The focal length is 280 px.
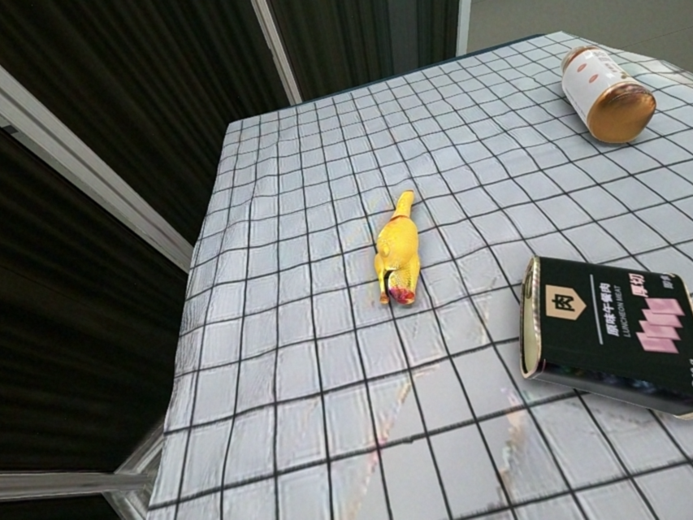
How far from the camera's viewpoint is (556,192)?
0.998 ft

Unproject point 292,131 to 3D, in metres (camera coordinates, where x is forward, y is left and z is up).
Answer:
(0.524, 0.097, 0.237)

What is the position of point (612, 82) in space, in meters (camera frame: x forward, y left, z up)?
(0.299, -0.306, 0.204)

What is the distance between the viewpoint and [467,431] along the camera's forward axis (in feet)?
0.639

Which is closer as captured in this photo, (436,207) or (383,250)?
(383,250)

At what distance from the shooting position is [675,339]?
15.3 cm

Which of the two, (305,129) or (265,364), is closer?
(265,364)

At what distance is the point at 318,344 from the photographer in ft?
0.856

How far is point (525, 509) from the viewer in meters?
0.164

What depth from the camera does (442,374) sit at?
0.220 meters

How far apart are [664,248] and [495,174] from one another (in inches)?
6.97

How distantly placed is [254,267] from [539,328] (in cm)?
28.9

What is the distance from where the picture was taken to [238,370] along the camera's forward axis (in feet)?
0.872

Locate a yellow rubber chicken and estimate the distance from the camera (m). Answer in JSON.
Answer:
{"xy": [403, 276], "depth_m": 0.266}

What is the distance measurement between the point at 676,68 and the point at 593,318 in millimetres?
523

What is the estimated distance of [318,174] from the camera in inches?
16.77

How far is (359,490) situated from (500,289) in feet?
0.638

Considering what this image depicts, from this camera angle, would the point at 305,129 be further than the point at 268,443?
Yes
